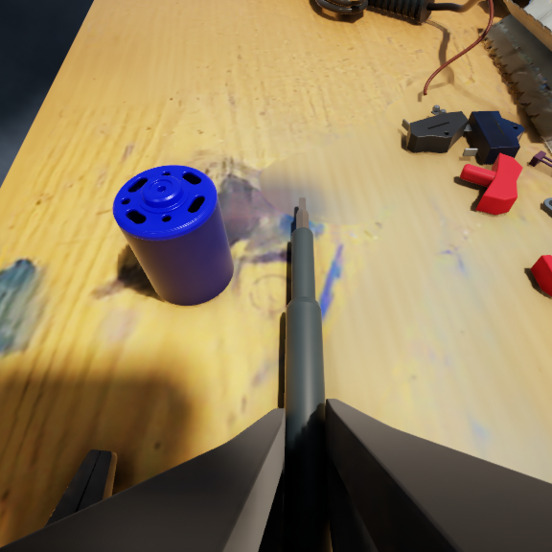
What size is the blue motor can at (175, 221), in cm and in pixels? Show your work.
Real size ≈ 4.1 cm
Opposite edges: (146, 170), (217, 295)
Size in the image = √((217 - 146)² + (295 - 170)²) = 144 px
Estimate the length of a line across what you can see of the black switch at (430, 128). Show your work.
Real size ≈ 2.5 cm
Opposite edges: (404, 128), (465, 128)
Size in the image = 465 - 404 = 61 px
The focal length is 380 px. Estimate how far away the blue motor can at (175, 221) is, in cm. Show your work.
Depth = focal length × real size / size in the image = 380 × 4.1 / 144 = 10.8 cm
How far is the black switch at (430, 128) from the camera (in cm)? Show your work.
Depth = focal length × real size / size in the image = 380 × 2.5 / 61 = 15.6 cm
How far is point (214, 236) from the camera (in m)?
0.103
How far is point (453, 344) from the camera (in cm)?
11.1
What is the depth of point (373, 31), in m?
0.231
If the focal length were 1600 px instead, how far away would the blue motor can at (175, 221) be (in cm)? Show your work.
Depth = focal length × real size / size in the image = 1600 × 4.1 / 144 = 45.6 cm
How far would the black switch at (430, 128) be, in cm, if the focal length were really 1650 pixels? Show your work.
Depth = focal length × real size / size in the image = 1650 × 2.5 / 61 = 67.6 cm
